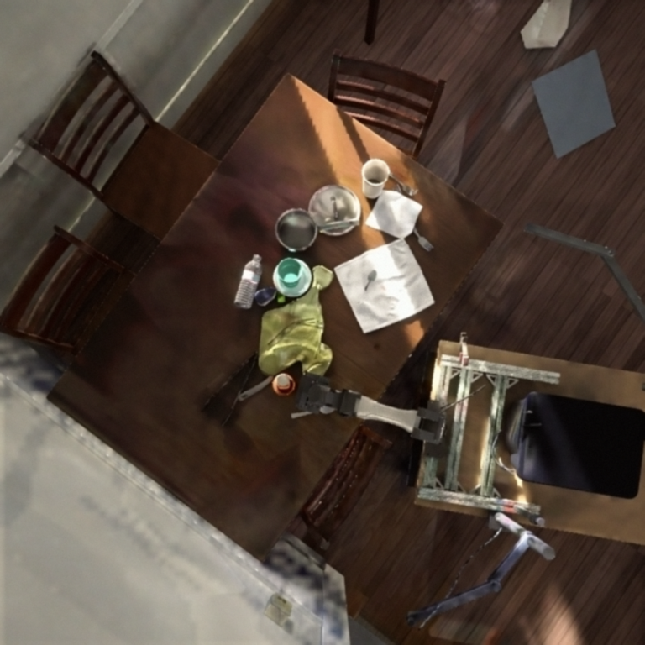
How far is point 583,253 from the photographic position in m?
3.344

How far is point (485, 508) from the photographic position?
97.33 inches

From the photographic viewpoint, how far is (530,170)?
339.1 centimetres

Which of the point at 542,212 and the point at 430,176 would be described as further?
the point at 542,212

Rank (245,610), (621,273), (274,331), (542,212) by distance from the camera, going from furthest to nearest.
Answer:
(542,212)
(274,331)
(621,273)
(245,610)

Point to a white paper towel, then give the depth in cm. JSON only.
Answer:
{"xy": [396, 297], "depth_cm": 255.8}

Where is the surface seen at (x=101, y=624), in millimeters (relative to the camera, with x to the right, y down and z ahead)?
(-435, 594, 1374)

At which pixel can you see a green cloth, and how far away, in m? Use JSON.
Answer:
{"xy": [305, 330], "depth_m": 2.521}

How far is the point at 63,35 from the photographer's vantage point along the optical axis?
7.630ft

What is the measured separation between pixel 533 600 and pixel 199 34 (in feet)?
9.716

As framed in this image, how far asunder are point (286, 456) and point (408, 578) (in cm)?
109.8

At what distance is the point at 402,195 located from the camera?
8.557ft

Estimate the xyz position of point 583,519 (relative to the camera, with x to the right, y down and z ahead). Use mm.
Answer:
(918, 693, 2459)

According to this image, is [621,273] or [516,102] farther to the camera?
[516,102]

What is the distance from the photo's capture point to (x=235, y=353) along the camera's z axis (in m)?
2.550

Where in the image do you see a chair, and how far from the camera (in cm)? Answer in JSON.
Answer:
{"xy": [55, 247], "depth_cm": 244.1}

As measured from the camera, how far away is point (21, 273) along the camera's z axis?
3092 mm

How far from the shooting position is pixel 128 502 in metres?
2.149

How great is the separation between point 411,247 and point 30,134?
1.426m

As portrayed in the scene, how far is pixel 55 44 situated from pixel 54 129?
11.88 inches
